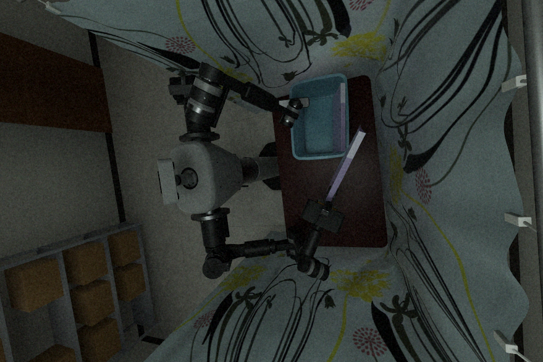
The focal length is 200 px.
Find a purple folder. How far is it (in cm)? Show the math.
Position in the image: (337, 120)
Opposite edges: (338, 87), (338, 151)
Size in the image = 151 - 87 = 64 px
Physical size ≈ 32.0 cm
Depth = focal length × physical size / size in the image = 200 × 32.0 / 64 = 100.0 cm
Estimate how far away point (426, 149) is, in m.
0.467
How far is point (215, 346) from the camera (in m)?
0.656
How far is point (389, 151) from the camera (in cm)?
86.3
